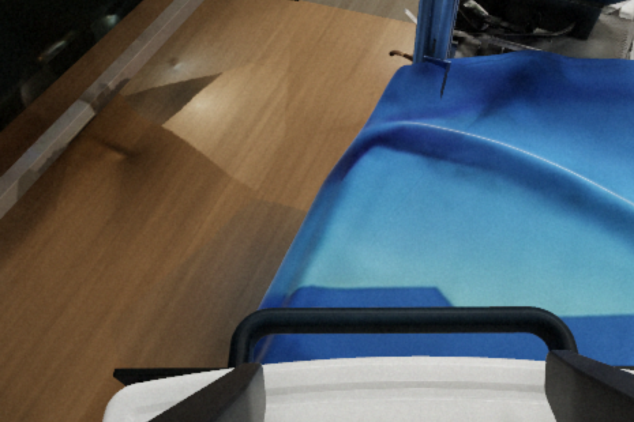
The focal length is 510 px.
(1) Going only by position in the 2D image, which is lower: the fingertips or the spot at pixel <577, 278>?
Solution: The fingertips.
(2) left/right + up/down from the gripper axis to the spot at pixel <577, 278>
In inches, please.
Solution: Right 6.2 in, down 2.4 in.
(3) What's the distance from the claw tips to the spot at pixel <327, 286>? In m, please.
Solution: Around 0.275 m.
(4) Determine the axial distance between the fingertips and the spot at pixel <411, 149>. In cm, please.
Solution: Around 34.7 cm.
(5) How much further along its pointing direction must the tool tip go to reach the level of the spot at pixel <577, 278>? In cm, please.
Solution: Around 26.3 cm.
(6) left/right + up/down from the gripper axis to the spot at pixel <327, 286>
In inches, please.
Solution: Left 1.1 in, down 2.7 in.
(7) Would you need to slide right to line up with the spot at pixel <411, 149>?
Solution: Yes.
